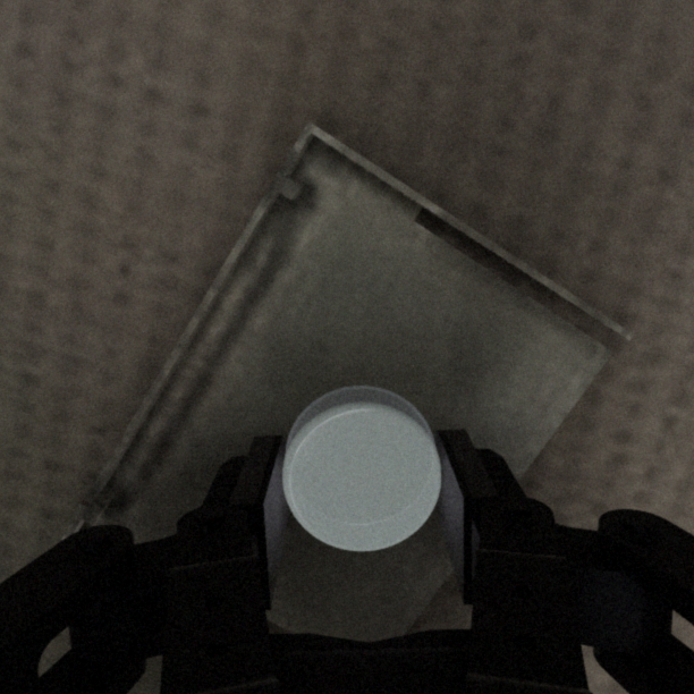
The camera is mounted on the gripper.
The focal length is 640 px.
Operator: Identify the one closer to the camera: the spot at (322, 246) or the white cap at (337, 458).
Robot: white cap at (337, 458)
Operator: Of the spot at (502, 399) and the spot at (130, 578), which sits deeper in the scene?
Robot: spot at (502, 399)
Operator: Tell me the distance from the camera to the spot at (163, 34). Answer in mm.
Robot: 161
